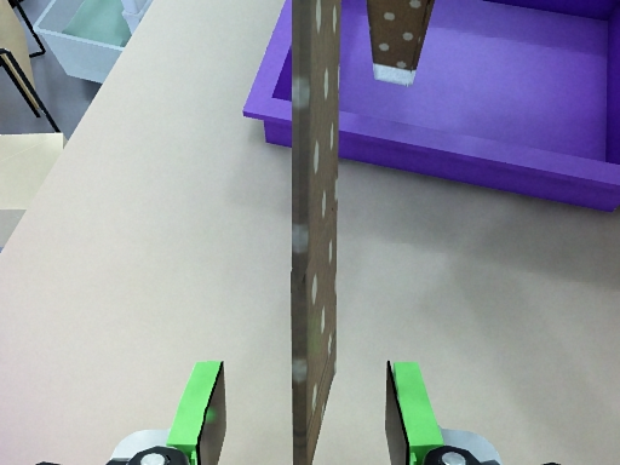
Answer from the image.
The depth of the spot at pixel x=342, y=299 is 52 centimetres.
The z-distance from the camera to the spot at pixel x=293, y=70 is 13 centimetres.
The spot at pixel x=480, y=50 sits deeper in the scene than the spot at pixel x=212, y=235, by 10 centimetres.
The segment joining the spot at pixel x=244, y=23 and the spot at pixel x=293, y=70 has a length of 59 centimetres.
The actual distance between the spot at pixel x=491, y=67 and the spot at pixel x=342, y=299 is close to 32 centimetres.
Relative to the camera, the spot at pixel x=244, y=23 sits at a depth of 68 centimetres.
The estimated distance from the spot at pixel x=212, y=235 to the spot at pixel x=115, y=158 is 14 centimetres.
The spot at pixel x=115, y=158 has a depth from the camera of 59 centimetres.
